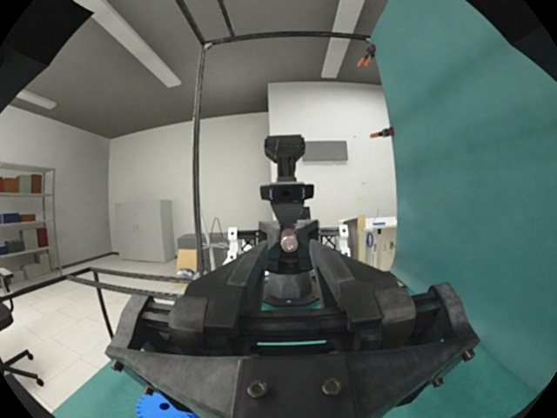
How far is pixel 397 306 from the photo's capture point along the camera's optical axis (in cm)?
6.6

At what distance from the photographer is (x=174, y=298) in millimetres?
608

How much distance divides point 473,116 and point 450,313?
0.474 m

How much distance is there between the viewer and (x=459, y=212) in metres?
0.390

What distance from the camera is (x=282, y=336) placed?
77mm

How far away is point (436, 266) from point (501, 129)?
1.254 ft

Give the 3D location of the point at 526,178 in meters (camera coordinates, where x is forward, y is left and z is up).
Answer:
(0.194, -0.405, 0.049)

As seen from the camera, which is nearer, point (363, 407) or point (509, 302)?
point (363, 407)

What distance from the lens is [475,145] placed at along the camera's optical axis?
31.7 cm

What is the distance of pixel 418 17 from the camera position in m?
0.369

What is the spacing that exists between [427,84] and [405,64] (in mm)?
149

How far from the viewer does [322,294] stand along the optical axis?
0.119 meters

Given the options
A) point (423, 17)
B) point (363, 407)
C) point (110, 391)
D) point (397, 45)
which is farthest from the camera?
point (397, 45)

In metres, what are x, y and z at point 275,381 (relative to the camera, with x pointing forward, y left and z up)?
(0.040, 0.001, -0.039)

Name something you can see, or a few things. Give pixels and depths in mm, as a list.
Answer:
- metal cylinder (290, 238): 156 mm

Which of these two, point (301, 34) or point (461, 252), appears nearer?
point (461, 252)

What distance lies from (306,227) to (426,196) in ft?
1.662

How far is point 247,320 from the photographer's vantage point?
81mm
